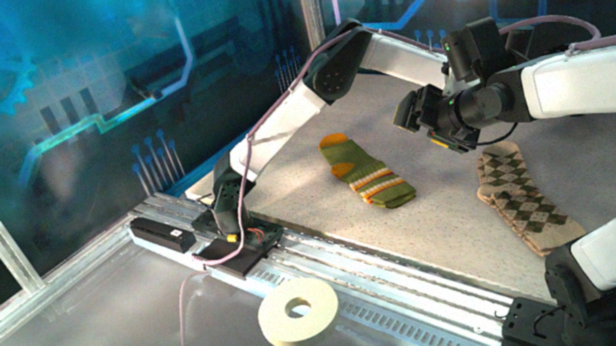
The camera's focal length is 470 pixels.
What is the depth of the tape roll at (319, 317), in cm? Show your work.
Real span ≈ 12.5 cm
Edges: (259, 311), (339, 311)
Span in the image = 339 − 259 = 80 px
Depth = focal length × real span / span in the image = 470 × 12.5 / 80 = 73.4 cm
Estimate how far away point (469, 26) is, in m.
0.560
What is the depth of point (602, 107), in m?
0.415
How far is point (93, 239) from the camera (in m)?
1.034
